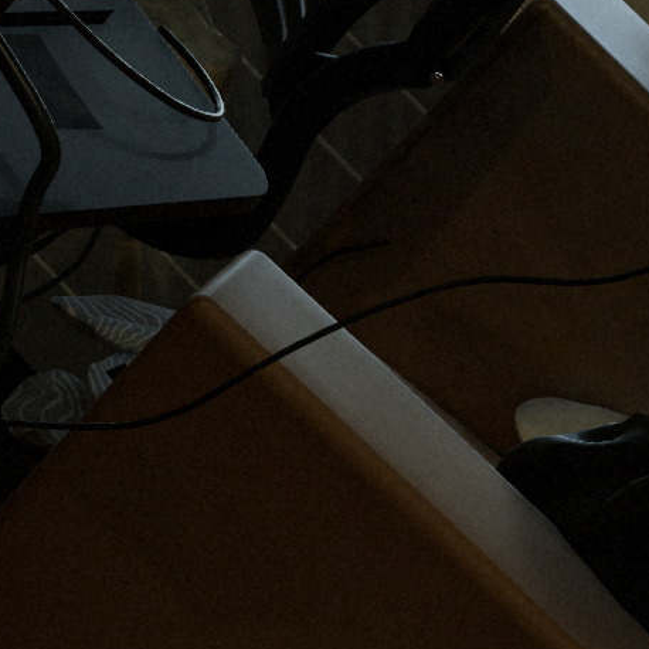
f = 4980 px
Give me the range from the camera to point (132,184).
about 2.82 meters
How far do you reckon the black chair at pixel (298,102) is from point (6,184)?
about 0.67 meters
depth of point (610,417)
about 3.55 meters
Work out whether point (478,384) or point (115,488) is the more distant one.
point (478,384)
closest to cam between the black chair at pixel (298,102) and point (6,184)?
point (6,184)
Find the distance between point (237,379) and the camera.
about 2.54 meters
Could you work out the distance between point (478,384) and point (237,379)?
about 1.05 meters
